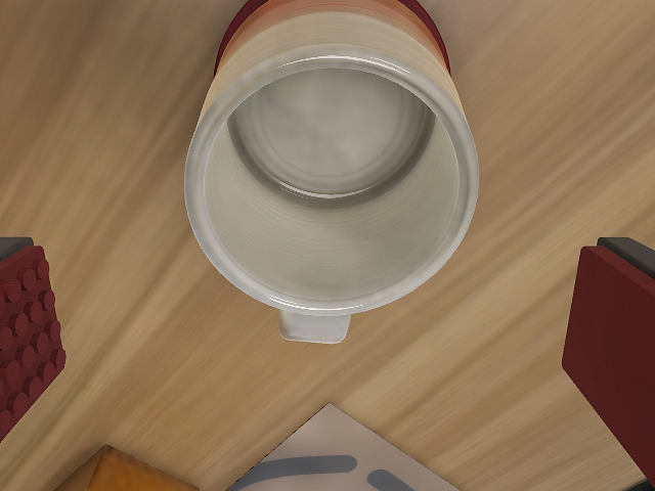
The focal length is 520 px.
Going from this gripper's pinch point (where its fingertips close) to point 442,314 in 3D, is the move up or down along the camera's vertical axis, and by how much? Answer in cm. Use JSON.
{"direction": "down", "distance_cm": 2.7}

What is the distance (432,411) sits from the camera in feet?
0.95

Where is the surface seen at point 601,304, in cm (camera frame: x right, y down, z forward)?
(3.8, 0.8, 7.3)

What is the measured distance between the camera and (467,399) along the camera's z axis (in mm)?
284

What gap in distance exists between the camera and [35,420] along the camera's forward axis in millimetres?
294

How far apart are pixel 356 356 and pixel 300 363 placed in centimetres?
2.9

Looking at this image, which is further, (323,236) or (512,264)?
(512,264)

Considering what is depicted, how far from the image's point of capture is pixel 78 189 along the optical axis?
21.9cm

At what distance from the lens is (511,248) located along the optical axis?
0.764ft

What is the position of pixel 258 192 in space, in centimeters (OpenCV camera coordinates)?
(-2.5, -1.9, 19.1)

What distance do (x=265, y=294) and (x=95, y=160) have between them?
0.11 m

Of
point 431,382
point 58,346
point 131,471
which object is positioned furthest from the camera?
point 131,471

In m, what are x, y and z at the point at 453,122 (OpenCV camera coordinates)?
(0.028, -0.028, 0.118)

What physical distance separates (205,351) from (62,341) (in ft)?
0.23

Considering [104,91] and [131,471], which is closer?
[104,91]

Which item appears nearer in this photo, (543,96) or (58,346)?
(58,346)

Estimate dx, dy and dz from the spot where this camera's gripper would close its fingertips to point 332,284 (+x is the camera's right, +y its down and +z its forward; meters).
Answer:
(0.003, 0.006, 0.062)

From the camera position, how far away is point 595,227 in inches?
8.94

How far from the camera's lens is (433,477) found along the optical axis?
316mm

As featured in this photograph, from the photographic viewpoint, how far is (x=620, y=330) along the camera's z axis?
6.8cm

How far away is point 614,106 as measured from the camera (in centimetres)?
19.9

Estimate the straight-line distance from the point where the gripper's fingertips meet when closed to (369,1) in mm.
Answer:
98

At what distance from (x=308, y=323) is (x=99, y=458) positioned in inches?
8.09

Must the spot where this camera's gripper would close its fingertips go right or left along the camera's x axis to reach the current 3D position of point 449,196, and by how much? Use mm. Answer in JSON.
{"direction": "right", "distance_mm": 35}

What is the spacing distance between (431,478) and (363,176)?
0.680 feet

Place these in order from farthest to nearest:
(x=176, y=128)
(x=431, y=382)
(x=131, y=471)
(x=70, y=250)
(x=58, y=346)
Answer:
(x=131, y=471) → (x=431, y=382) → (x=70, y=250) → (x=176, y=128) → (x=58, y=346)
